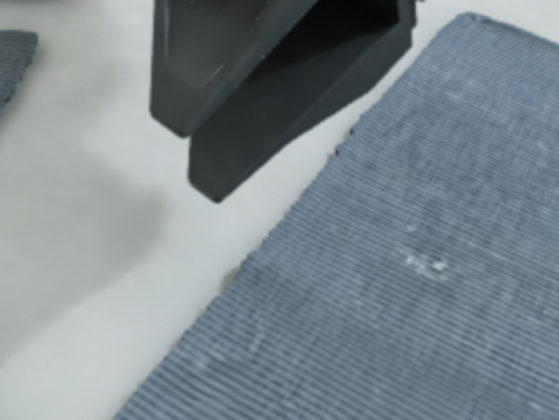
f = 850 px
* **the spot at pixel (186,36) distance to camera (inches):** 8.4
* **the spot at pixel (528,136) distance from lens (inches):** 14.3
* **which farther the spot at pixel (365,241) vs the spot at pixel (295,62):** spot at pixel (365,241)
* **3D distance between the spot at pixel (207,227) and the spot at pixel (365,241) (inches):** 2.2
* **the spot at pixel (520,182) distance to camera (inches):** 13.4
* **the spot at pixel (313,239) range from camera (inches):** 12.0
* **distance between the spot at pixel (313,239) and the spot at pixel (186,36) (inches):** 4.4
